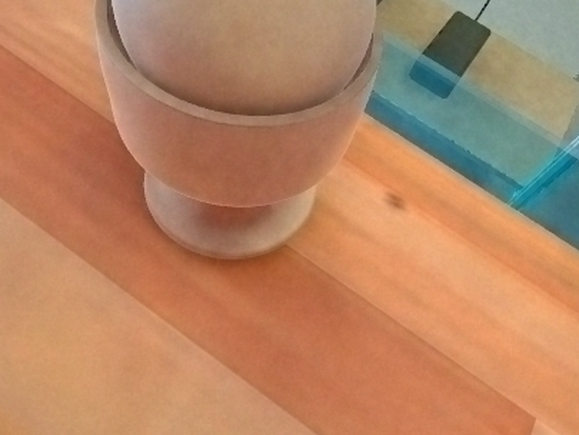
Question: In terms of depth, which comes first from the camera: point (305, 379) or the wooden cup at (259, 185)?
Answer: wooden cup at (259, 185)

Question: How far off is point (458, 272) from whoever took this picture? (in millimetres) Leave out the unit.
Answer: 127

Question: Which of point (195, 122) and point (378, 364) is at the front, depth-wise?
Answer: point (195, 122)

